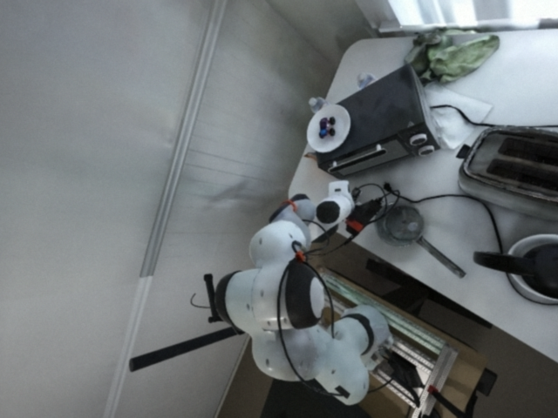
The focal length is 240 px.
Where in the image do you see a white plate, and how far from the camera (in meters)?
(323, 147), 0.910 meters

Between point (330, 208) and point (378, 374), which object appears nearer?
point (330, 208)

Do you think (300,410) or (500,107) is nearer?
(500,107)

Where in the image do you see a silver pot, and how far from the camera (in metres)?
[390, 231], 0.936 metres

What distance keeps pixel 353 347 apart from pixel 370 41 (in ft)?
3.81

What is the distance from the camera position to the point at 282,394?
1094 mm

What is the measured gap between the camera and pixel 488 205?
765mm

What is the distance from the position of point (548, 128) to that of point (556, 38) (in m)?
0.24

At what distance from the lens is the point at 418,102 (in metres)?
0.73

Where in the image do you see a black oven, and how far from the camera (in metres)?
[398, 100], 0.761 metres

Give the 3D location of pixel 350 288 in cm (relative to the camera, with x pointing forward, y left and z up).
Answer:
(100.7, -29.1, -32.4)

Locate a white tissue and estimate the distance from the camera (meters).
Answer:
(457, 125), 0.828 meters

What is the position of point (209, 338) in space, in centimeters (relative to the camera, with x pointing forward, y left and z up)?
(72.7, 20.9, -39.3)

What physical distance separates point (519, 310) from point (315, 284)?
67.0 cm

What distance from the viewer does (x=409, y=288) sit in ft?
4.29

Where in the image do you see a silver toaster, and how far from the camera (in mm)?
(537,168), 577 mm

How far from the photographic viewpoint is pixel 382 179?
975 mm

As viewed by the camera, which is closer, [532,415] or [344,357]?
[344,357]

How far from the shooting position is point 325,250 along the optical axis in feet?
6.41

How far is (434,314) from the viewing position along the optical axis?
4.778ft

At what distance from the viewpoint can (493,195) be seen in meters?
0.67

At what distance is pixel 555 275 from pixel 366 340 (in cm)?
46.6
